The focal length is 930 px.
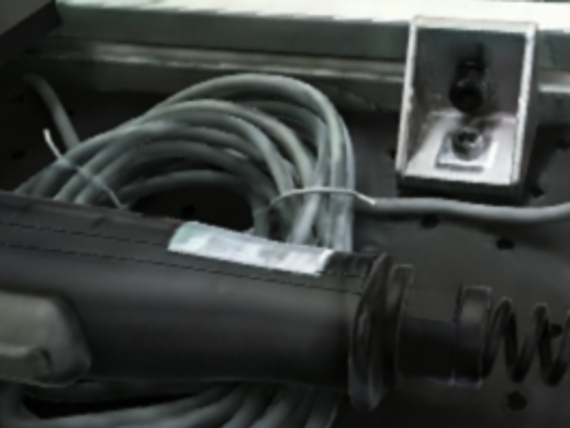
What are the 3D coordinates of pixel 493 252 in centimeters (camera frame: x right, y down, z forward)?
(6.2, 1.1, 27.1)

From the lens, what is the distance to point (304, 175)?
278mm

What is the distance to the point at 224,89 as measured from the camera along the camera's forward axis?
0.311m

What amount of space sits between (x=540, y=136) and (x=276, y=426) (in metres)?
0.143

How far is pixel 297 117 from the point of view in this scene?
303 mm

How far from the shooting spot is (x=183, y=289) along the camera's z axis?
0.719 ft

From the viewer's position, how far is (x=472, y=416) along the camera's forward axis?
0.232 m

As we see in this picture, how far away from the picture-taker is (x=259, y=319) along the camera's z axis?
215mm

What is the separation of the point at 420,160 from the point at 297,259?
86 millimetres

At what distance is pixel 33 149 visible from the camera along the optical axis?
0.348 meters

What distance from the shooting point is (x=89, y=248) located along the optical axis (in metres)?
0.229

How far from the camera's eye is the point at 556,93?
0.297 meters

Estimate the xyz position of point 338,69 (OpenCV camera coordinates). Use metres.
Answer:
(0.019, -0.050, 0.326)

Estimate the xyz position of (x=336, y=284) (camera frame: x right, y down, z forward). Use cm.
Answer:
(1.2, 1.7, 21.6)
